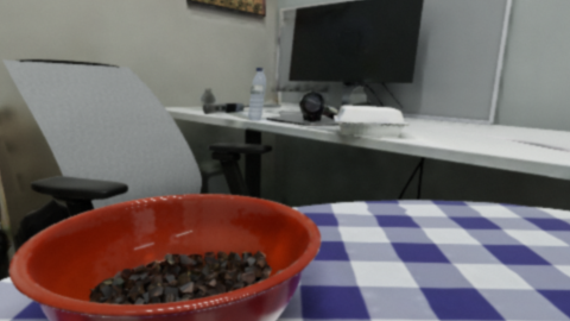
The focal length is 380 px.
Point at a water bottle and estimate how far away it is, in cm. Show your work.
Position in the image: (259, 95)
Opposite edges: (255, 121), (260, 67)
Span in the image = sqrt((260 - 255)^2 + (121 - 67)^2) = 54 px
Physical span ≈ 18.2 cm
Distance = focal length * physical span / span in the image = 380 * 18.2 / 54 = 128.1 cm
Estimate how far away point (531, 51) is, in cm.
142.5
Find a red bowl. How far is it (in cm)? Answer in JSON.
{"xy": [280, 232], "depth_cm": 27.6}
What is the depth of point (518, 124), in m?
1.485
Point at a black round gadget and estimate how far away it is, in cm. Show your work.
Position in the image: (311, 102)
Opposite edges: (315, 91), (320, 120)
Span in the image = sqrt((320 - 315)^2 + (120 - 91)^2) = 29 px
Physical span ≈ 9.9 cm
Distance = focal length * physical span / span in the image = 380 * 9.9 / 29 = 129.7 cm
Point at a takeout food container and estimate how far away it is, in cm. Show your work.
Position in the image: (390, 124)
Opposite edges: (335, 119), (407, 122)
Span in the image = sqrt((407 - 335)^2 + (122 - 119)^2) = 72 px
Physical span ≈ 20.0 cm
Distance = focal length * physical span / span in the image = 380 * 20.0 / 72 = 105.6 cm
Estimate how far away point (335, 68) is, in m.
1.757
